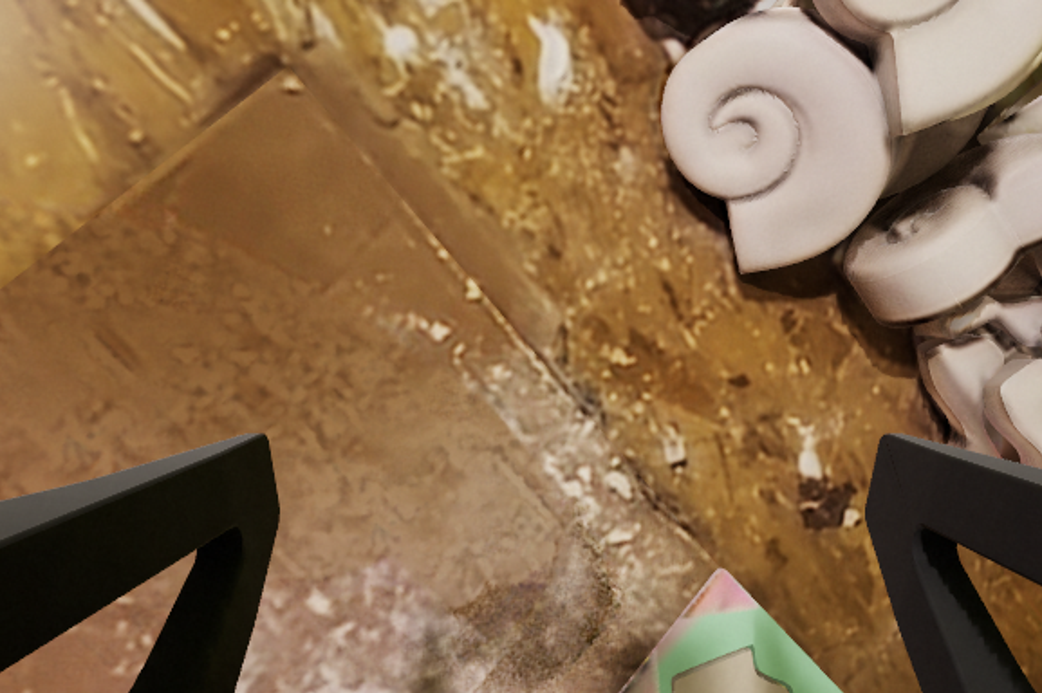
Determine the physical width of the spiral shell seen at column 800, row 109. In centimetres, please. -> Approximately 6.1 centimetres.
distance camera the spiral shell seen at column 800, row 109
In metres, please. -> Approximately 0.242 metres.
